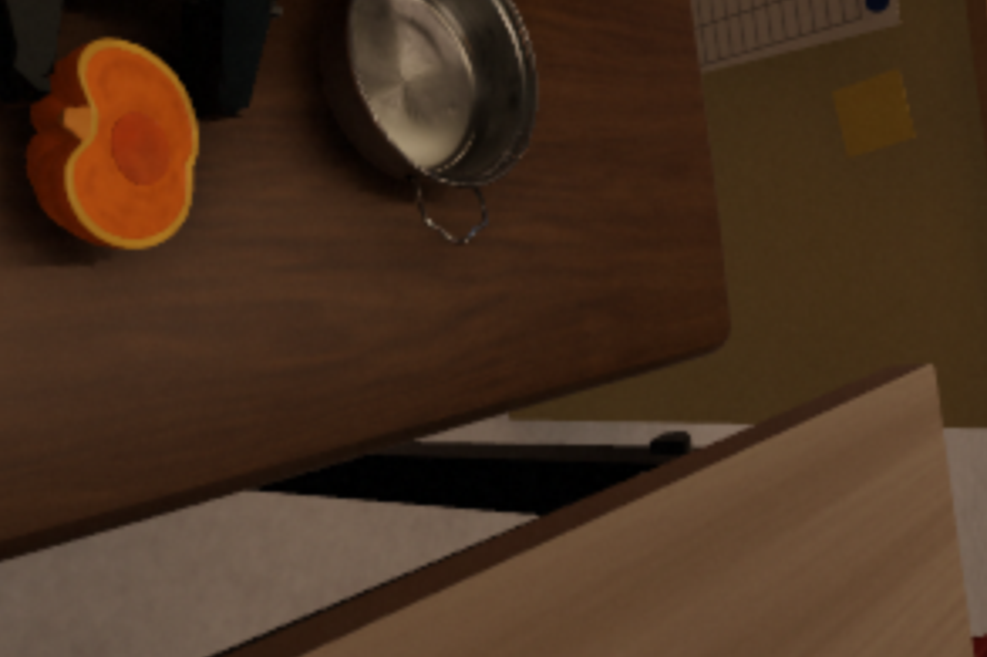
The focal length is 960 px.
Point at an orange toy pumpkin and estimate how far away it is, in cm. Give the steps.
Position in the image: (85, 180)
Edges: (104, 245), (121, 40)
Size in the image = sqrt((121 - 104)^2 + (245 - 40)^2) = 206 px
Real size ≈ 6.0 cm
Depth = focal length * real size / size in the image = 960 * 6.0 / 206 = 28.0 cm
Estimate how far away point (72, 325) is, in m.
0.286
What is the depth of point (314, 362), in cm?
34.8
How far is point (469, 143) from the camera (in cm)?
41.4
